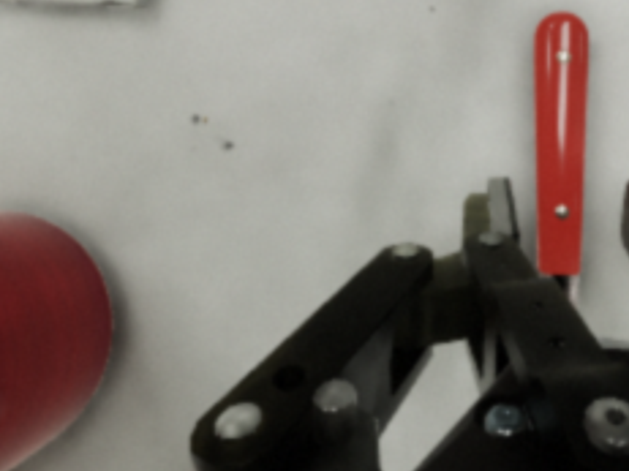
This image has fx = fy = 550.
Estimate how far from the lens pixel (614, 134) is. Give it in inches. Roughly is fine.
~7 inches.

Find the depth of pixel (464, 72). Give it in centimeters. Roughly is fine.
~18 centimeters.

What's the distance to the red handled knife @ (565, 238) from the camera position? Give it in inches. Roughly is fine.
~6 inches.

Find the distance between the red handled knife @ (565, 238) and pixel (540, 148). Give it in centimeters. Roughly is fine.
~3 centimeters.

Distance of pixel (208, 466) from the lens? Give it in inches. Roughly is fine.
~3 inches.

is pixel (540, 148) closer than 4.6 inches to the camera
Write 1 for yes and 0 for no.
0

